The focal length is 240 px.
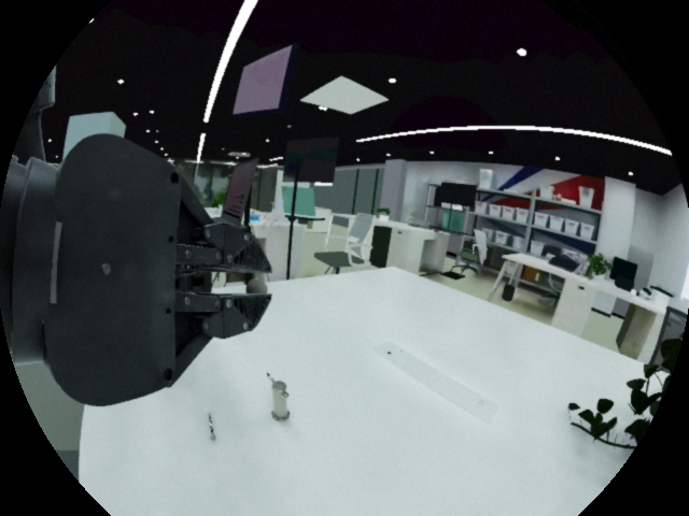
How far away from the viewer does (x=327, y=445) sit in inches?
9.68

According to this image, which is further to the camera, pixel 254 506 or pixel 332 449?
pixel 332 449

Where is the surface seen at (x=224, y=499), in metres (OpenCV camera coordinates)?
(-0.129, 0.259, 0.138)

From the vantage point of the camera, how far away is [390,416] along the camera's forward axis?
0.31 meters

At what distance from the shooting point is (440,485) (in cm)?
18.1

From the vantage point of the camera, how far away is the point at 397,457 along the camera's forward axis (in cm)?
23.1

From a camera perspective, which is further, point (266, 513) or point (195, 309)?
point (266, 513)

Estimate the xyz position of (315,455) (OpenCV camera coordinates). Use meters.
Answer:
(-0.036, 0.248, 0.228)

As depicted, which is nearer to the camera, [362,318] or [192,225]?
[192,225]

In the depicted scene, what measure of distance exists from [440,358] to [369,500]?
13.87 inches

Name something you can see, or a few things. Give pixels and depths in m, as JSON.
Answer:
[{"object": "flat white strip", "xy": [459, 397], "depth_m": 0.340}, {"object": "thick silver metal pin", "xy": [279, 386], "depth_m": 0.269}]

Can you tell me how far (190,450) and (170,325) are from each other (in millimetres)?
282

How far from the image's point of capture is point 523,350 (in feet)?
1.58

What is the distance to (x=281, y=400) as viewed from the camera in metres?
0.27

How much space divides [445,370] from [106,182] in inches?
20.94

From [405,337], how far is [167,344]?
0.56 metres

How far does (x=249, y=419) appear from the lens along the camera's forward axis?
26.5 cm

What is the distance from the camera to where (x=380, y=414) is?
0.31 metres
